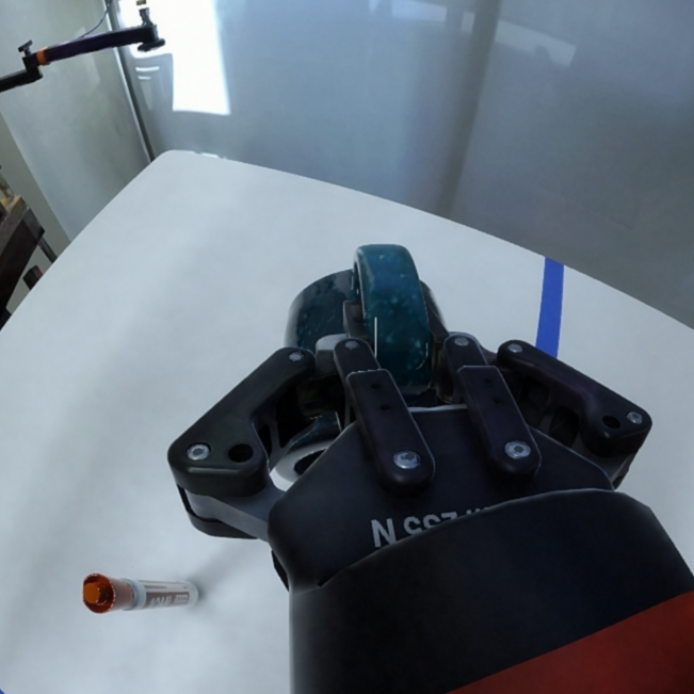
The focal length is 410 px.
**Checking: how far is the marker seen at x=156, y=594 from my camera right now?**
16.9 centimeters

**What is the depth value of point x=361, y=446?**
9.4 centimeters

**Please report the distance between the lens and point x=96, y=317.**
33.3 centimeters

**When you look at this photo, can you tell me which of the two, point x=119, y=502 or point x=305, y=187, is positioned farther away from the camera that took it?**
point x=305, y=187

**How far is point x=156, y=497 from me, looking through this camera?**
26.0 centimeters

